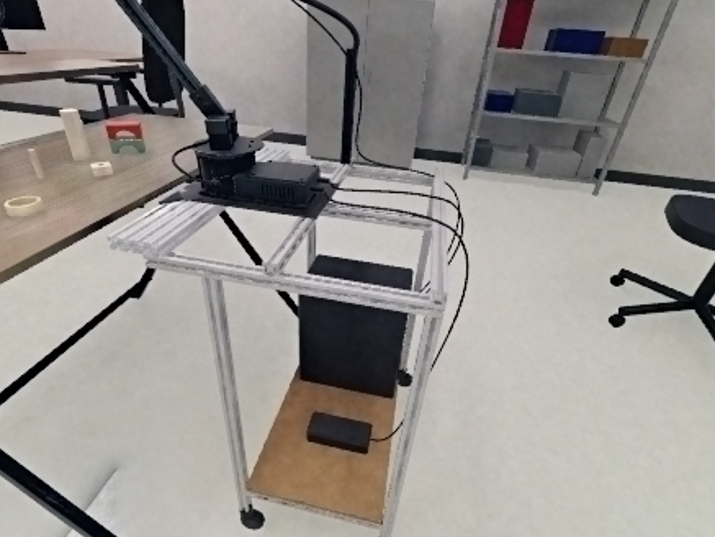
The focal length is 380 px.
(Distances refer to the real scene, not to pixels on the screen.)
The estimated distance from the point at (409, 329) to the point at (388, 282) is 27.9 centimetres.
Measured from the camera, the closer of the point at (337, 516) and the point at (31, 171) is the point at (31, 171).
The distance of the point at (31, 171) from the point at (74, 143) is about 8.8 centimetres.
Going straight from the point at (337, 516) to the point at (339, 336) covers 35.4 centimetres.
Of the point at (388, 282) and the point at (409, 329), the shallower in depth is the point at (388, 282).
